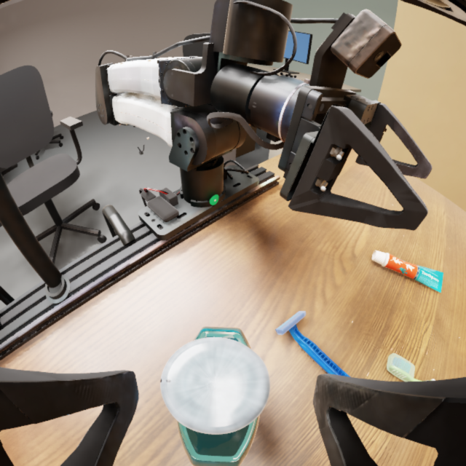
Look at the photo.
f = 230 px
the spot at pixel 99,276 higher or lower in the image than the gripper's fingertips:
higher
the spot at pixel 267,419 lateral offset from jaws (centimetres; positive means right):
+3.6
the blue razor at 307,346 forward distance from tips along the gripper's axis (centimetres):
14.9
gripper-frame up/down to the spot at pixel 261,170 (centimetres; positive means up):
+21.6
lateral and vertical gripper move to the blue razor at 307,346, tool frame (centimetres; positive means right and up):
[+8.1, -4.4]
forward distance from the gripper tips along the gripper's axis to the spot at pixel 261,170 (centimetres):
34.4
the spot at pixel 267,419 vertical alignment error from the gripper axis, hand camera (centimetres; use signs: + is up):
-10.6
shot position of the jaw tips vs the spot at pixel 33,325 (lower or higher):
lower
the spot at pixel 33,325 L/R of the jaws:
left
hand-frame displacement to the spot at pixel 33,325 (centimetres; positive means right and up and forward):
[-23.6, -3.8, +12.6]
